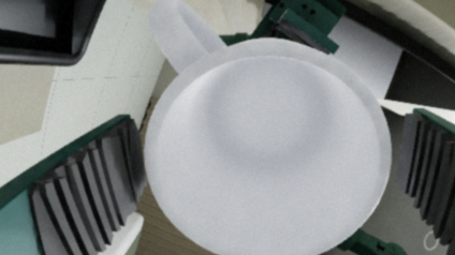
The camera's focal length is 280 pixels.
**Question:** How big is the sideways gap from the hand to the spot at (x=188, y=130), and which way, in cm?
**Answer:** To be in line with the spot at (x=188, y=130), the fingertips should slide 3.0 cm left.

**Question:** What distance is the white cup from the robot's fingertips, in cm?
**Answer:** The white cup lies roughly 4.4 cm from the fingertips.

